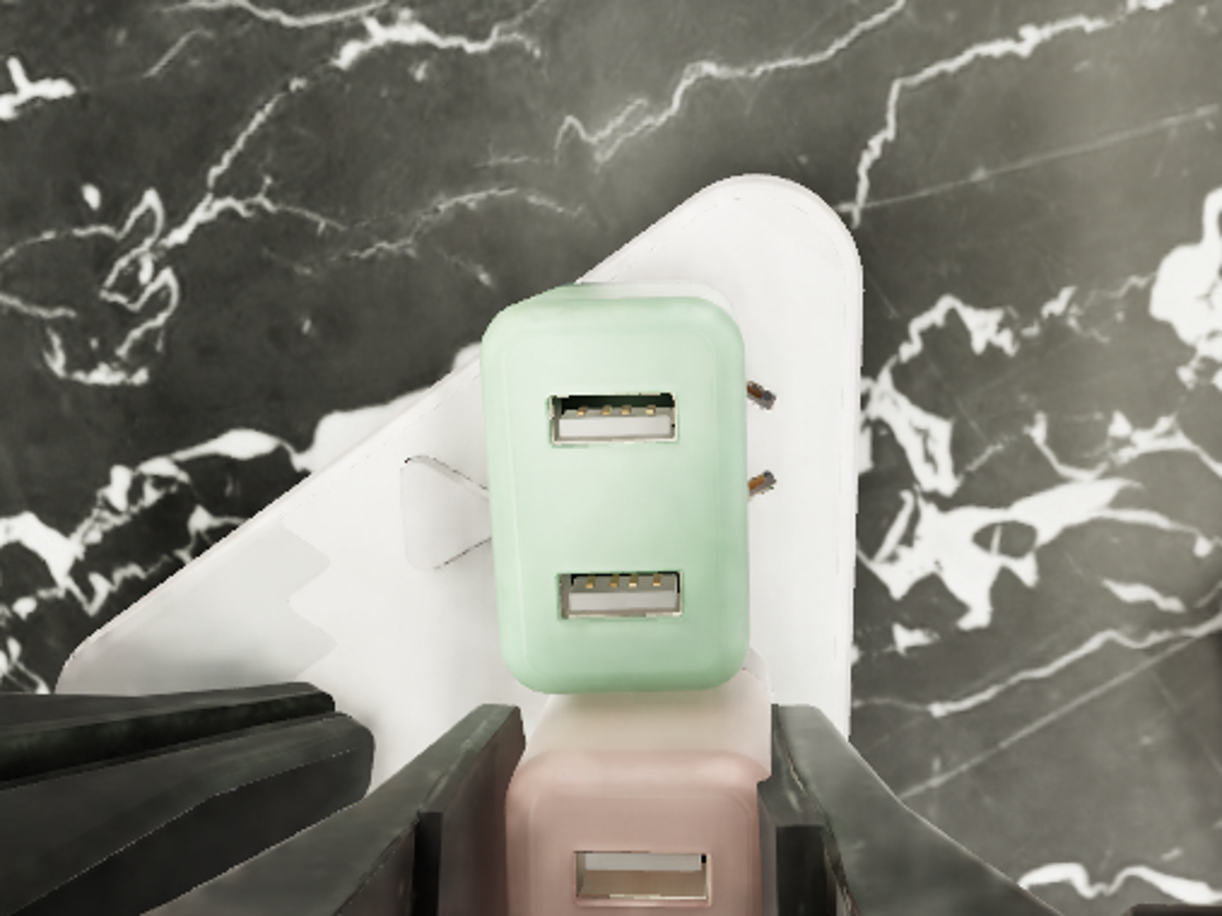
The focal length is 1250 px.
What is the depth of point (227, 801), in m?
0.160
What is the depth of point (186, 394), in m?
0.223
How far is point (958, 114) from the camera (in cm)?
18.3
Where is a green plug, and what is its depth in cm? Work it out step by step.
Location: (654, 389)
Edge pixels: (610, 282), (624, 693)
Size in pixels = √((624 - 610)² + (693 - 282)²) = 411 px
Physical size ≈ 4.2 cm
Distance = focal length · physical size / size in pixels = 1250 · 4.2 / 411 = 12.8 cm
